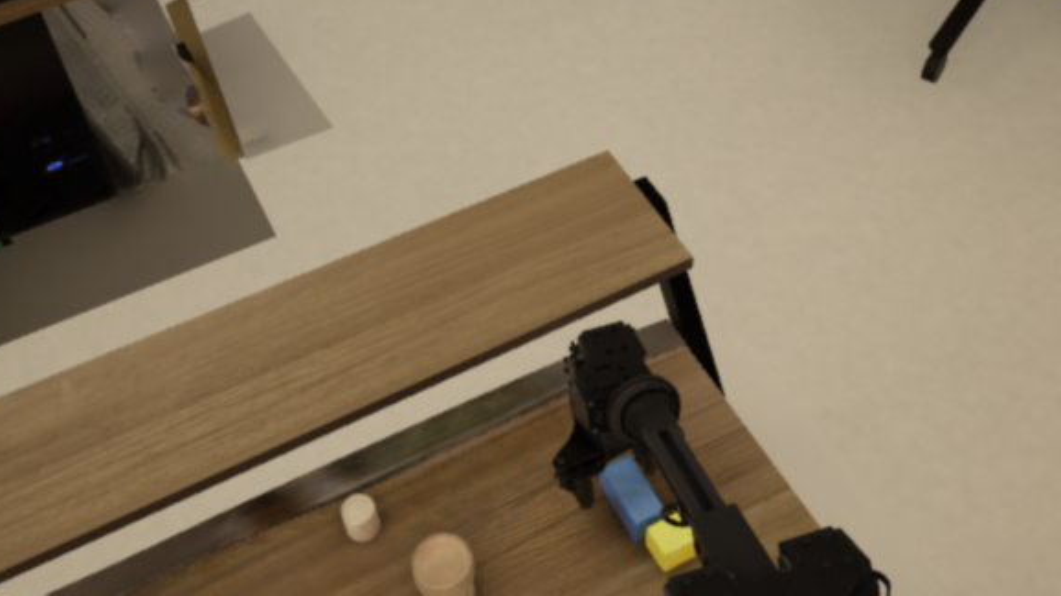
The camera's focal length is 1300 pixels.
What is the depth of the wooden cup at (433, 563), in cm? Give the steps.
Actual size ≈ 4.9 cm
Endpoints: (411, 563), (473, 563)
Apparent size = 473 − 411 = 62 px
Depth = focal length × actual size / apparent size = 1300 × 4.9 / 62 = 102.7 cm
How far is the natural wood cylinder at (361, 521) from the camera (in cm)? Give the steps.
Actual size ≈ 4.1 cm
Endpoints: (353, 495), (368, 540)
Apparent size = √((368 − 353)² + (540 − 495)²) = 47 px
Depth = focal length × actual size / apparent size = 1300 × 4.1 / 47 = 113.4 cm
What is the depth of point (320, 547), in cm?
109.4
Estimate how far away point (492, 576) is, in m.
1.06
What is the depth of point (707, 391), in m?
1.16
